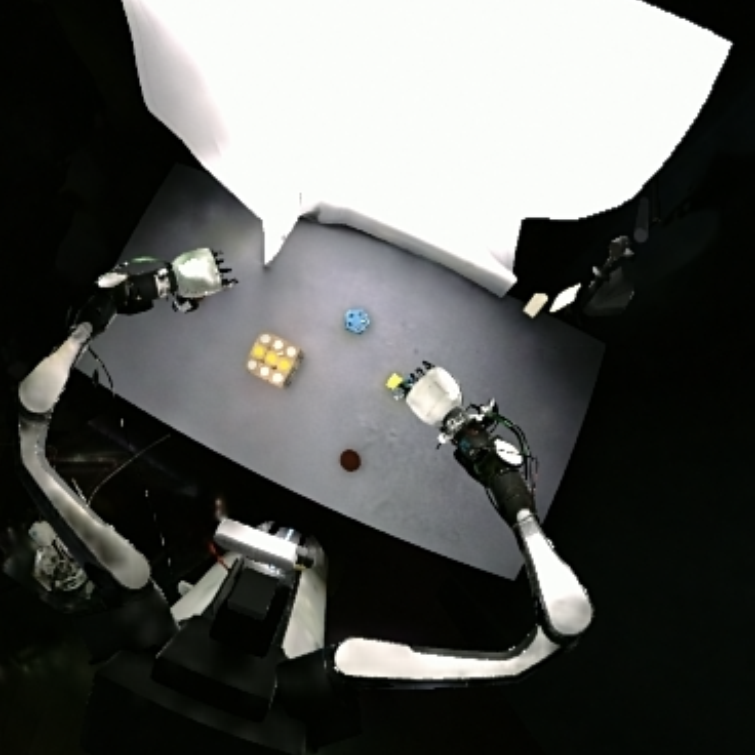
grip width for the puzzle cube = 107 millimeters
